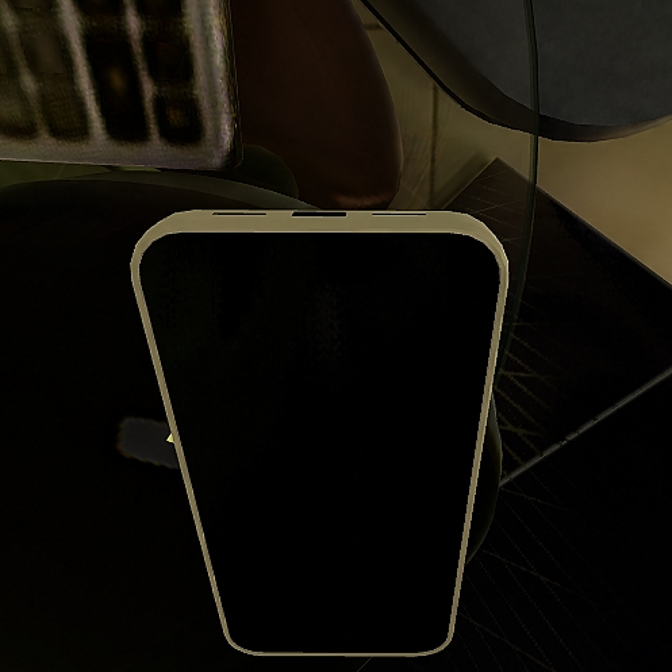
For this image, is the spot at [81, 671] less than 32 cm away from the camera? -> yep
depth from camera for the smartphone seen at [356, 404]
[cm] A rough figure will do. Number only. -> 12
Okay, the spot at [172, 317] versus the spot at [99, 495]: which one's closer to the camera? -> spot at [172, 317]
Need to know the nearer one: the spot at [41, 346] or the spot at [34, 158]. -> spot at [41, 346]
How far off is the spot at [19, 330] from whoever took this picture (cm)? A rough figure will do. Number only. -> 12
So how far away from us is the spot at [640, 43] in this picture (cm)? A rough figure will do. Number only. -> 27
